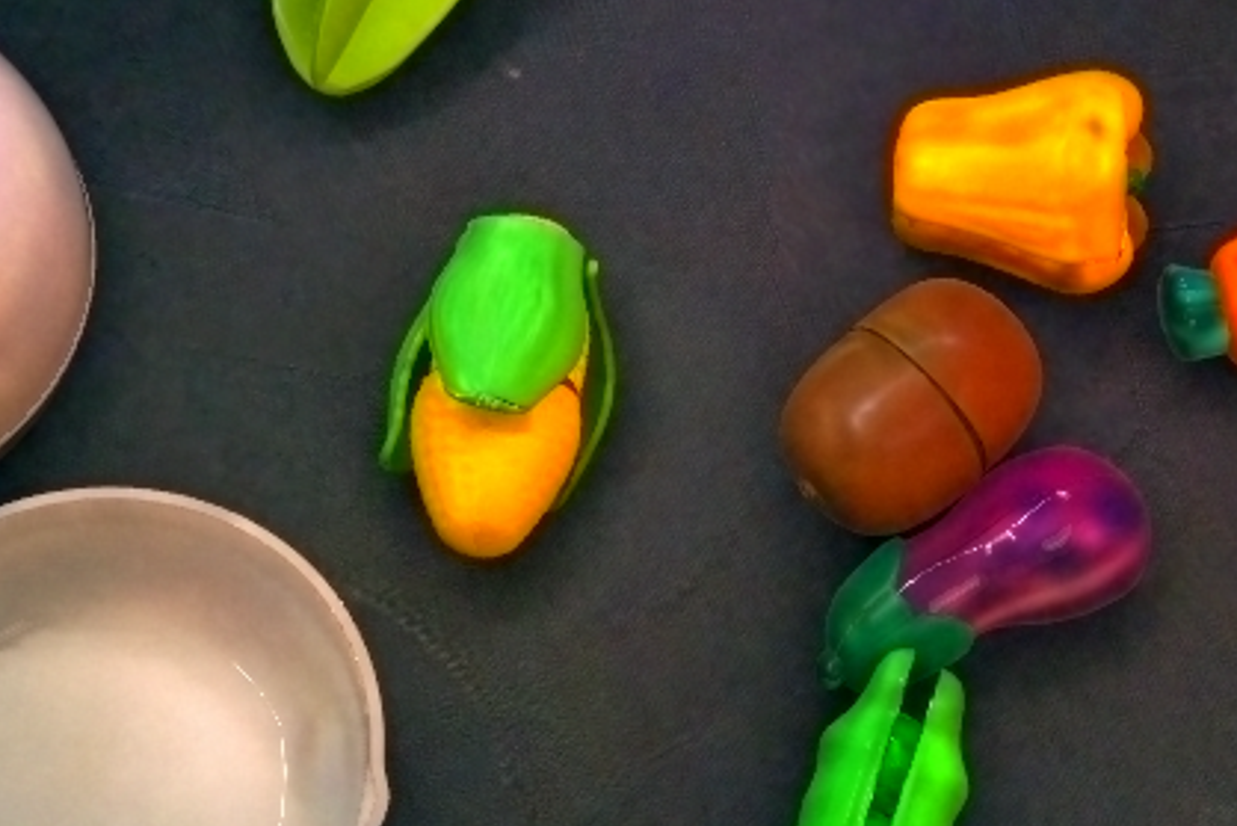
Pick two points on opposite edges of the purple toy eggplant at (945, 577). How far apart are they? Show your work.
Real size ~ 7.6 cm
Endpoints: (825, 626), (1142, 498)
Apparent size = sqrt((1142 - 825)**2 + (626 - 498)**2) = 342 px
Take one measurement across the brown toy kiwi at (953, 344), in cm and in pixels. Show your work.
Real size ~ 4.1 cm
Endpoints: (902, 290), (1026, 423)
Apparent size = sqrt((1026 - 902)**2 + (423 - 290)**2) = 182 px
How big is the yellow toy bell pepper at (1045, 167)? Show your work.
Real size ~ 5.5 cm
Endpoints: (894, 167), (1130, 167)
Apparent size = 1130 - 894 = 236 px
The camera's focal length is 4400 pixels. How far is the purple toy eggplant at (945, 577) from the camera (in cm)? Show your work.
Distance from the camera = focal length * real size / apparent size = 4400 * 7.6 / 342 = 97.8 cm
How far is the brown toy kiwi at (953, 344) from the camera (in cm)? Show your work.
Distance from the camera = focal length * real size / apparent size = 4400 * 4.1 / 182 = 99.1 cm
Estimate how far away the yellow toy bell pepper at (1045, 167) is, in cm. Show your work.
Distance from the camera = focal length * real size / apparent size = 4400 * 5.5 / 236 = 102.5 cm
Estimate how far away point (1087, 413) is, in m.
1.025
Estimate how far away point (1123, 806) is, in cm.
98.1
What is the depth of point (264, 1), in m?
1.046
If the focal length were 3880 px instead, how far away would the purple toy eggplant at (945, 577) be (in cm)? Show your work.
Distance from the camera = focal length * real size / apparent size = 3880 * 7.6 / 342 = 86.2 cm
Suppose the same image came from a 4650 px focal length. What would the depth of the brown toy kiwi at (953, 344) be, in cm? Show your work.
Distance from the camera = focal length * real size / apparent size = 4650 * 4.1 / 182 = 104.8 cm
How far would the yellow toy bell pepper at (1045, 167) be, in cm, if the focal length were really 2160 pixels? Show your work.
Distance from the camera = focal length * real size / apparent size = 2160 * 5.5 / 236 = 50.3 cm
